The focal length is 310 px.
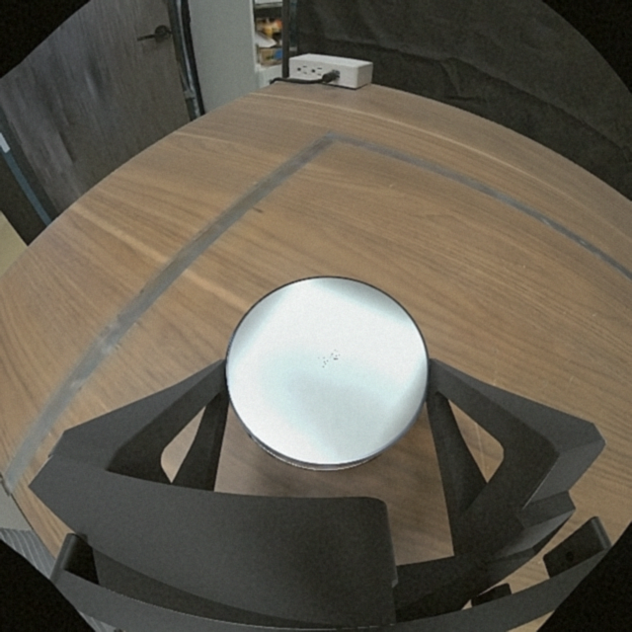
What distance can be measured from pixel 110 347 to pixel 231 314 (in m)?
0.091

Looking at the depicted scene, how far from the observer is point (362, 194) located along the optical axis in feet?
0.865

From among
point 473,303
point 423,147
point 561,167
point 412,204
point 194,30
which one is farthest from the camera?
point 194,30

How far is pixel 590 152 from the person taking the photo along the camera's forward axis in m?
0.379

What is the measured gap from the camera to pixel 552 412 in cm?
6.1

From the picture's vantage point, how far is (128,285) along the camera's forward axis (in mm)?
209

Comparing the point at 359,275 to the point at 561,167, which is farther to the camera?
the point at 561,167

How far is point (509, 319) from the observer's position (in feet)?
0.638

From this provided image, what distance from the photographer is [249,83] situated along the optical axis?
4.171 feet

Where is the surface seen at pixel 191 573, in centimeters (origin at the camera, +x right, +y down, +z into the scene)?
(-1.9, 3.8, 3.2)

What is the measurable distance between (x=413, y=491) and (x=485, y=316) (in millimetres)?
127

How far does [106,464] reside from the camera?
0.148ft

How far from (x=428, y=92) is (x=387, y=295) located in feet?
2.001

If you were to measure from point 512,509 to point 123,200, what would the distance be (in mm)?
370

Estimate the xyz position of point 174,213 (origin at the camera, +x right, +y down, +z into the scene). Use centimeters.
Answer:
(-12.8, -9.2, 25.2)

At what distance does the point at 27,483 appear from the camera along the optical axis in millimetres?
124

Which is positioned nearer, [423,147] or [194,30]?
[423,147]

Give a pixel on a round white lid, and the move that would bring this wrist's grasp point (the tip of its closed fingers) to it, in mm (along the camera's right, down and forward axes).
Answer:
(295, 391), offset (-13, 5, -13)

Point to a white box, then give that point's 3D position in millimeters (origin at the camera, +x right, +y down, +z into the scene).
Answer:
(303, 73), at (-23, -442, 449)
